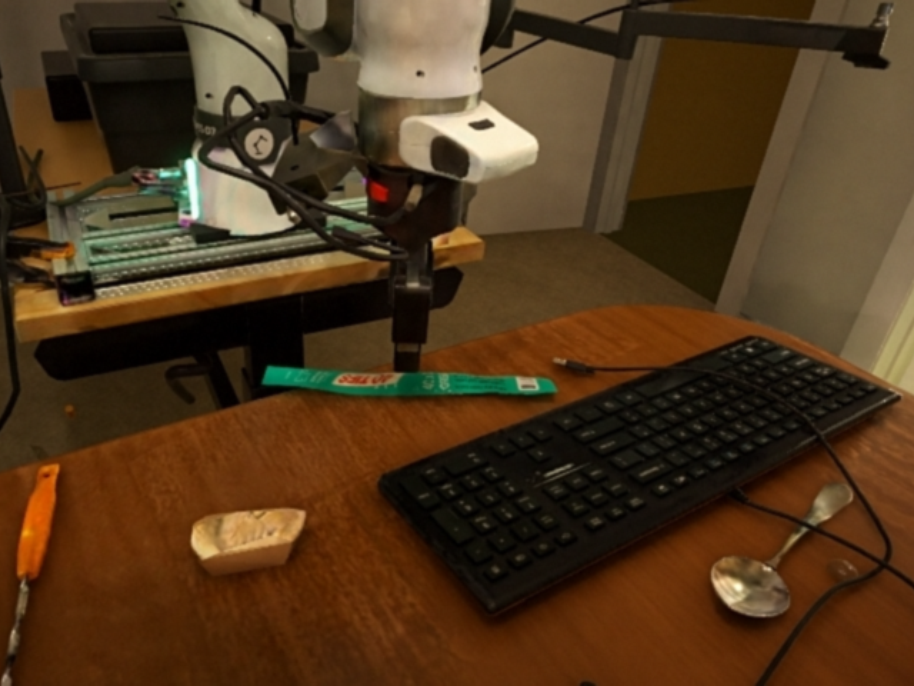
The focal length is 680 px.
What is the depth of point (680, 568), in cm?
45.1
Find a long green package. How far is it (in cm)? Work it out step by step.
Location: (520, 386)
Endpoints: (264, 378), (556, 389)
Apparent size = sqrt((556 - 264)**2 + (389 - 378)**2) = 292 px
Physical size ~ 26.1 cm
Distance = focal length * physical size / apparent size = 680 * 26.1 / 292 = 60.8 cm
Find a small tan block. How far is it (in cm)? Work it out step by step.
Location: (270, 536)
Endpoints: (191, 547), (298, 537)
Apparent size = sqrt((298 - 191)**2 + (547 - 537)**2) = 107 px
Physical size ~ 6.7 cm
Distance = focal length * physical size / apparent size = 680 * 6.7 / 107 = 42.6 cm
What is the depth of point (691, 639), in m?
0.406
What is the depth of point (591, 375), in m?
0.646
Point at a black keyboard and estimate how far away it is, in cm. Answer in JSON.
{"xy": [494, 528], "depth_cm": 44.9}
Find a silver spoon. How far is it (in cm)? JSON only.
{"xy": [759, 583], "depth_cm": 43.9}
